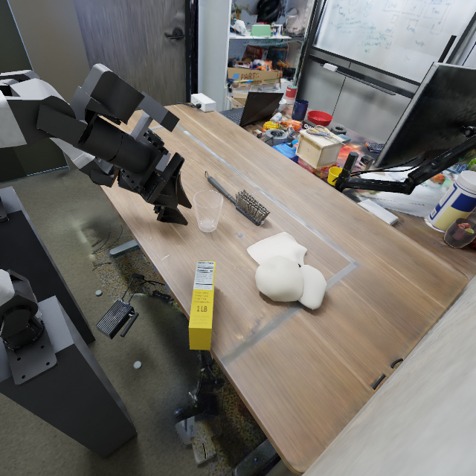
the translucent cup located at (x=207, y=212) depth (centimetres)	77
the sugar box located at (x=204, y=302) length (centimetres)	19
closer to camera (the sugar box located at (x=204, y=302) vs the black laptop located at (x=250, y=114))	sugar box
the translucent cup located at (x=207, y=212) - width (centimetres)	7
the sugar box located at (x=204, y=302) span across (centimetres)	4
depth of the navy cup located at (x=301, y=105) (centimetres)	166
